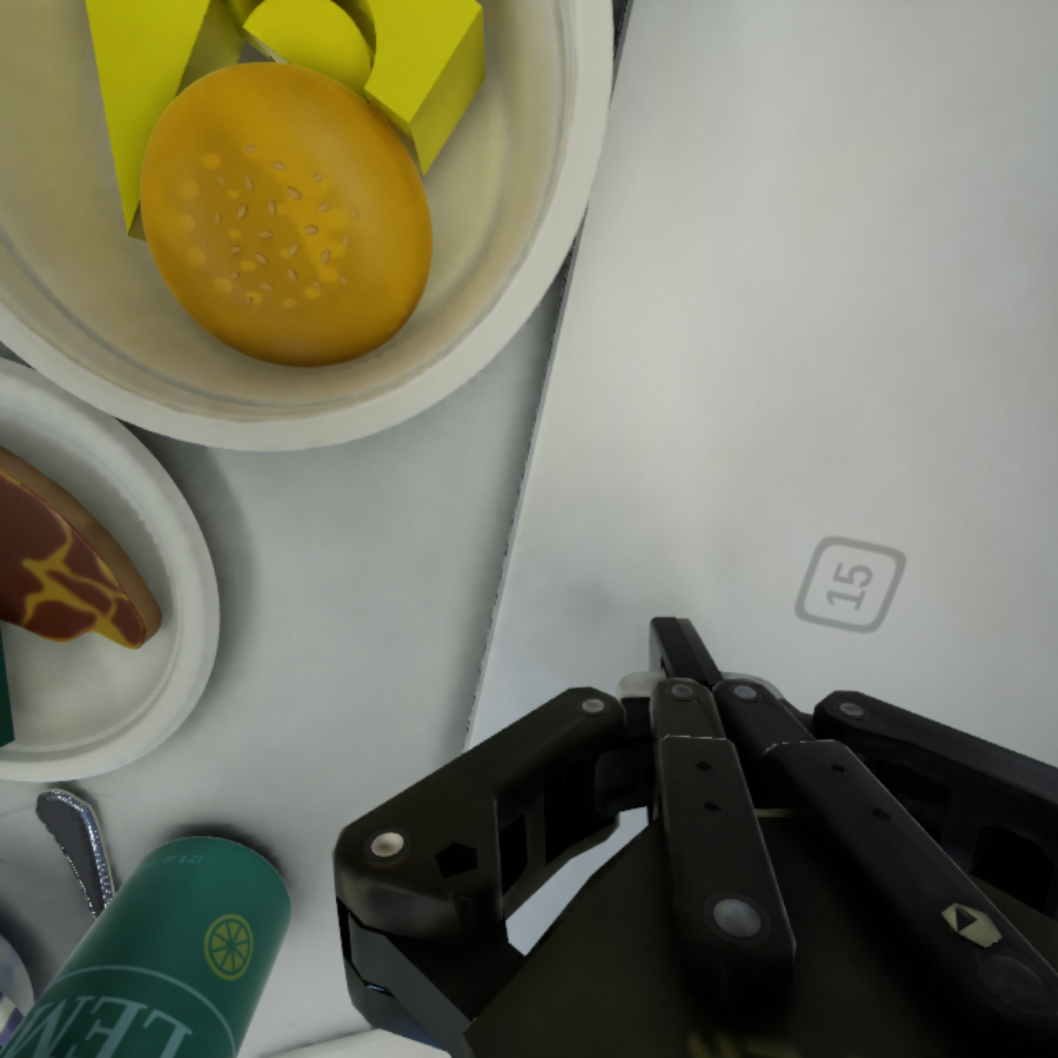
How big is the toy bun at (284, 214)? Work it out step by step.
Real span ≈ 6.7 cm
Endpoints: (141, 214), (430, 214)
Span in the image = 430 − 141 = 289 px
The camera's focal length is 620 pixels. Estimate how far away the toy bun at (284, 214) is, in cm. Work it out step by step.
Depth = focal length × real span / span in the image = 620 × 6.7 / 289 = 14.4 cm
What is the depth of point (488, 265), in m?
0.168
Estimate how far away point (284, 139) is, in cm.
13.8
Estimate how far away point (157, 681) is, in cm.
21.9
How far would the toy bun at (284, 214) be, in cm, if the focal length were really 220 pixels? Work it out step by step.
Depth = focal length × real span / span in the image = 220 × 6.7 / 289 = 5.1 cm
